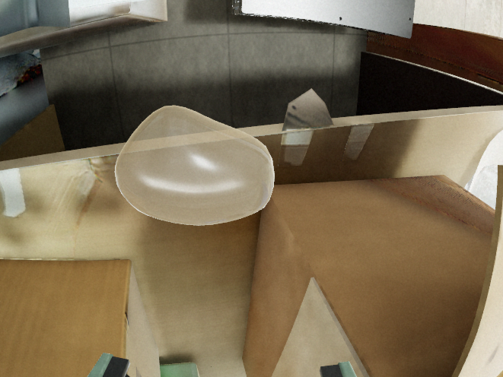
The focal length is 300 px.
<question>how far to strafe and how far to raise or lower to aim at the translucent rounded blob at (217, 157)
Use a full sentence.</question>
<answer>Aligning the claw with the translucent rounded blob in the gripper's own frame takes 13 millimeters to the left and 67 millimeters up.</answer>
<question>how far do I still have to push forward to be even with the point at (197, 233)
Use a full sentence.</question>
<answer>Along the gripper's pointing direction, the point at (197, 233) lies ahead of the fingertips by 192 millimeters.</answer>
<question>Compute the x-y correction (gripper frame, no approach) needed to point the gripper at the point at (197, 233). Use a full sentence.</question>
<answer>To line the gripper up with the point at (197, 233) in its own frame, it should move 45 millimeters to the left and 31 millimeters down.</answer>
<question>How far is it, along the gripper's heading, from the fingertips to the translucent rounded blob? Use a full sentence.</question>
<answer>To be level with the translucent rounded blob, the gripper must still advance 119 millimeters.</answer>
